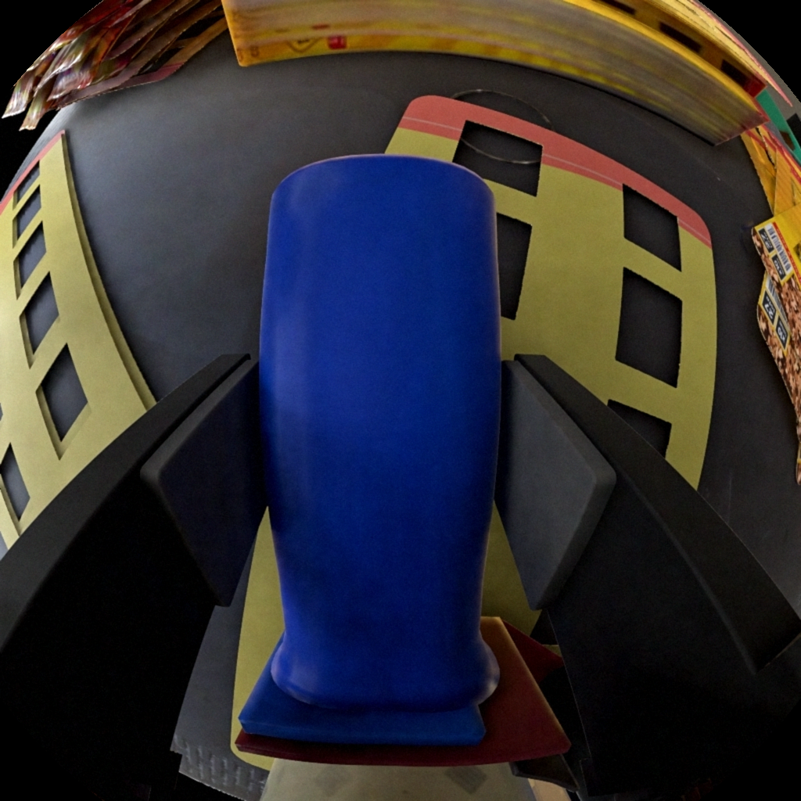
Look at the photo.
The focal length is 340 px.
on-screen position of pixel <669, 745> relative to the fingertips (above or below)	below
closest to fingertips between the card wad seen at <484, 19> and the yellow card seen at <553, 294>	the yellow card
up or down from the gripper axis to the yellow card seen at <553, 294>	up
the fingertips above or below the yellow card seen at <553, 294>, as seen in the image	below
